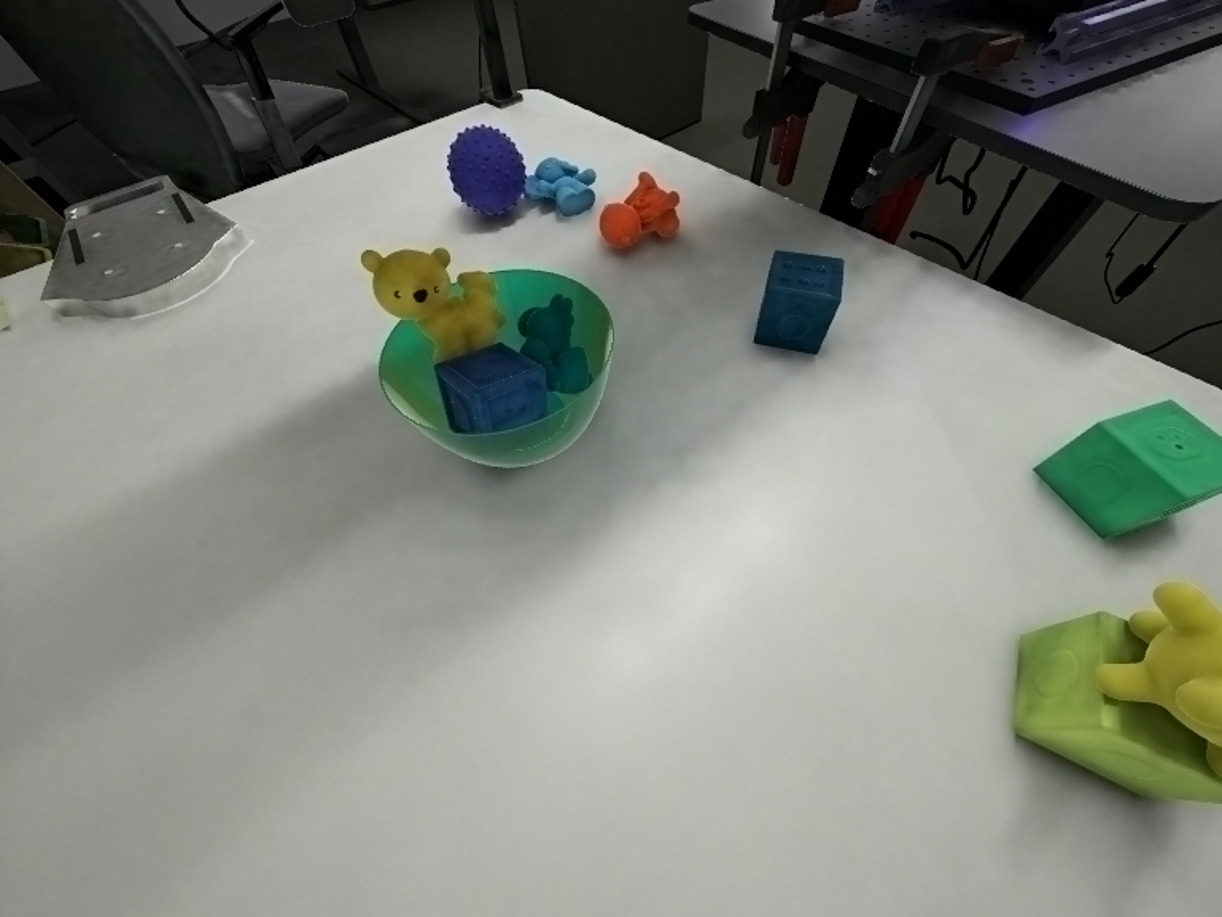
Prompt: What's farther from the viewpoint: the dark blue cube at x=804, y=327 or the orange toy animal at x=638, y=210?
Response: The orange toy animal is further.

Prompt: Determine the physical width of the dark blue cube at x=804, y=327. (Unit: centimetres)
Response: I'd say 5.5 cm.

